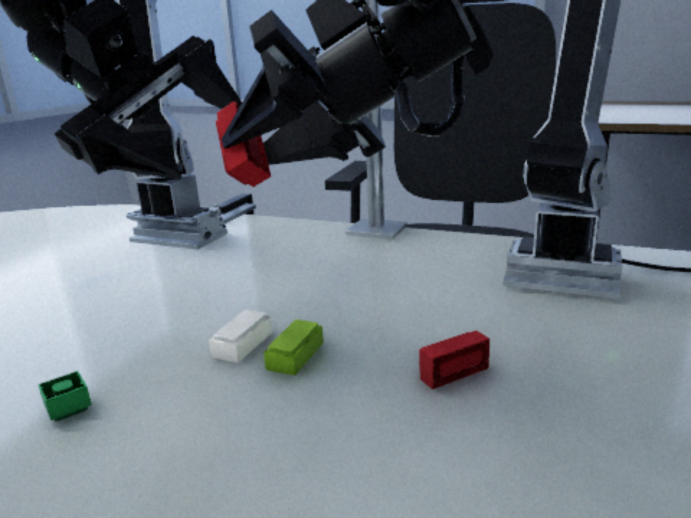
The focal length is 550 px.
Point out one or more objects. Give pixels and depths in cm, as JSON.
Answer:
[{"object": "red toy brick", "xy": [251, 160], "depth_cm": 44.9}, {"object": "small green toy brick", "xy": [53, 393], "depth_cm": 47.2}, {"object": "lime green toy brick", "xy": [308, 338], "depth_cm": 53.5}, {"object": "white toy brick", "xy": [245, 328], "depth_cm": 55.0}]

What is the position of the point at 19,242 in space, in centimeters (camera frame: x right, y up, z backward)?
(-52.7, 2.7, -91.6)

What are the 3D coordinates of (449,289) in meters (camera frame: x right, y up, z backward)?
(0.128, -0.038, -0.670)

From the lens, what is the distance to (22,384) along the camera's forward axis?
523 mm

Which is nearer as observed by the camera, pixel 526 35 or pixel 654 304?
pixel 654 304

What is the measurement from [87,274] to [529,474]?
635 mm

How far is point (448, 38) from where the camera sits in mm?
381

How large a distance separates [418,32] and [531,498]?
1.066 ft

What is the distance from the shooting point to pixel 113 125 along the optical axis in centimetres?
47.0

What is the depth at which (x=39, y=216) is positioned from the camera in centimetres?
105.6

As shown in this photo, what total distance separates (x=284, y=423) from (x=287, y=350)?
7.7cm

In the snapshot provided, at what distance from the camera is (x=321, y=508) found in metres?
0.365

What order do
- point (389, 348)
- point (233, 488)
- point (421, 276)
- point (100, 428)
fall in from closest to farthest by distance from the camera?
point (233, 488) < point (100, 428) < point (389, 348) < point (421, 276)

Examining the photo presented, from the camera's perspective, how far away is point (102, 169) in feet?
1.637

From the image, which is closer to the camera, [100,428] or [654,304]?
[100,428]

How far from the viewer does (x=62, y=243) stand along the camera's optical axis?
0.900 metres

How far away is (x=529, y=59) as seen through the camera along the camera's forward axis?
1.527 metres

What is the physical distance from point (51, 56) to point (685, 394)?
63.3cm
